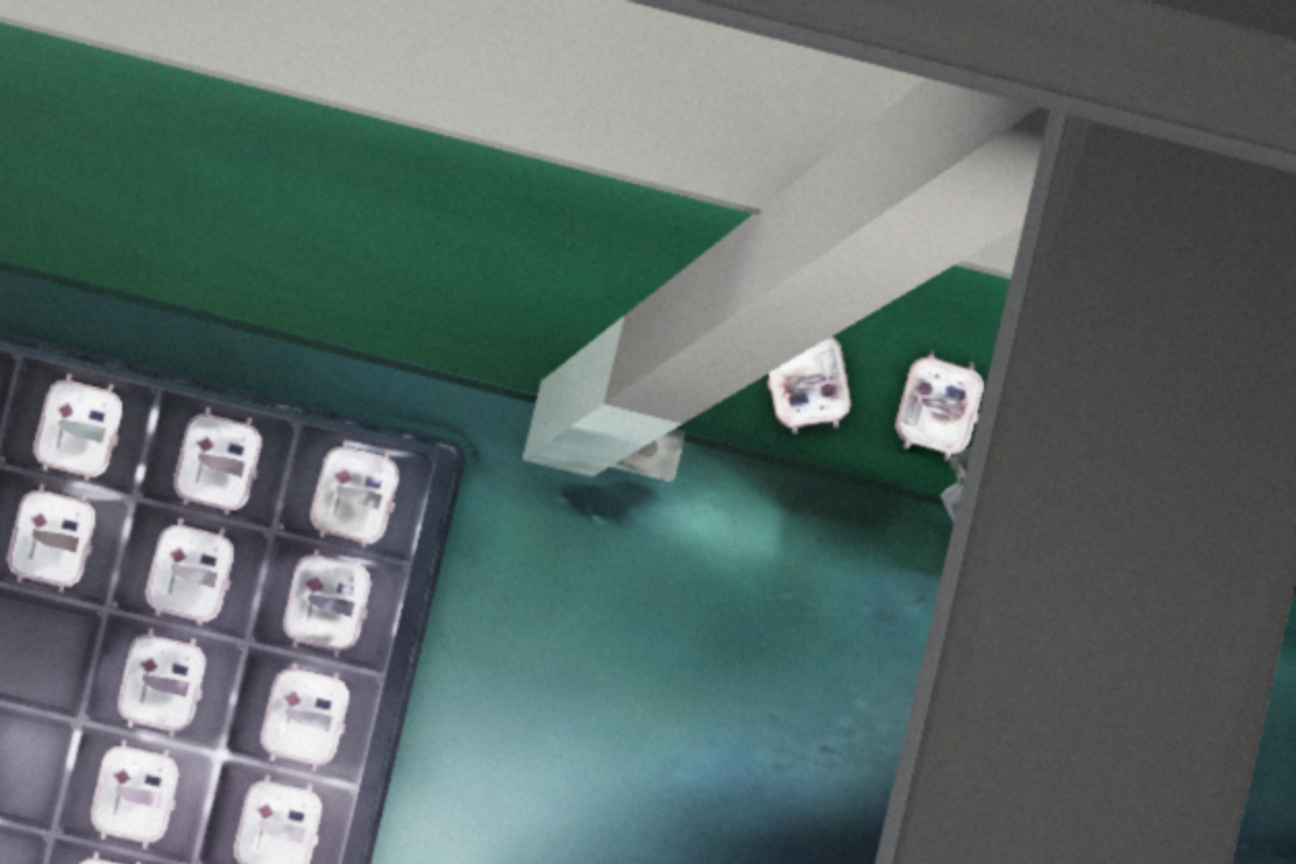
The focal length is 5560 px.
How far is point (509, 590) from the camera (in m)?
2.884
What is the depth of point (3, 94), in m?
2.876
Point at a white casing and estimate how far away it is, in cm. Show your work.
Position in the image: (228, 445)
Endpoints: (207, 506), (229, 419)
Span in the image = √((229 − 207)² + (506 − 419)²) = 90 px
Real span ≈ 4.7 cm
Distance from the camera = focal length × real span ÷ span in the image = 5560 × 4.7 ÷ 90 = 290.4 cm
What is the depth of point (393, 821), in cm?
286.8
